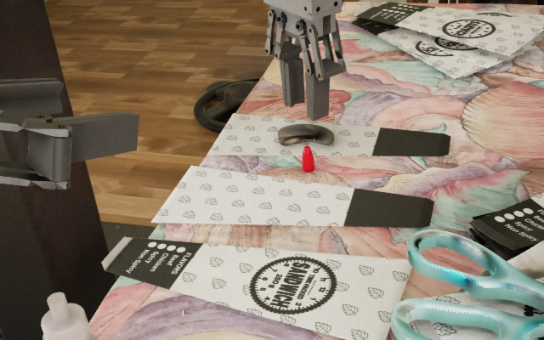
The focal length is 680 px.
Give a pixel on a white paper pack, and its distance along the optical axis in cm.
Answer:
[218, 272], 65.2 cm

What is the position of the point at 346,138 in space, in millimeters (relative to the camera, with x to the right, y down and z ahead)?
(94, -40, 854)

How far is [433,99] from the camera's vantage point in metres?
0.926

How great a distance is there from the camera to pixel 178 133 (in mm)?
2532

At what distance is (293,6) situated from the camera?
710 millimetres

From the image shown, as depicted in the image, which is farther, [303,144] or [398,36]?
[398,36]

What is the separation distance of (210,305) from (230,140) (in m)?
0.309

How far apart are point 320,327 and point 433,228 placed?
0.179 metres

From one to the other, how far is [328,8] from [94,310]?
59.9cm

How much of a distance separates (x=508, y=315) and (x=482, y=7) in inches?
35.60

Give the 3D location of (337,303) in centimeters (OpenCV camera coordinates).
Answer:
(5.8, 11.7, 59.8)

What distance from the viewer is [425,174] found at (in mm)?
768

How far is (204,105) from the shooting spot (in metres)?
2.649

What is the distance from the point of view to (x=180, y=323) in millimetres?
600

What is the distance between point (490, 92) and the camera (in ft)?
3.054

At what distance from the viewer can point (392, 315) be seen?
0.422 meters

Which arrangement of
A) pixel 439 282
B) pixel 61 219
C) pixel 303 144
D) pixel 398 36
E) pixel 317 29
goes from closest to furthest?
1. pixel 439 282
2. pixel 317 29
3. pixel 303 144
4. pixel 61 219
5. pixel 398 36

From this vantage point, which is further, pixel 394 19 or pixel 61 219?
pixel 394 19

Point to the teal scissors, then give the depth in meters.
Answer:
(512, 283), 0.438 meters
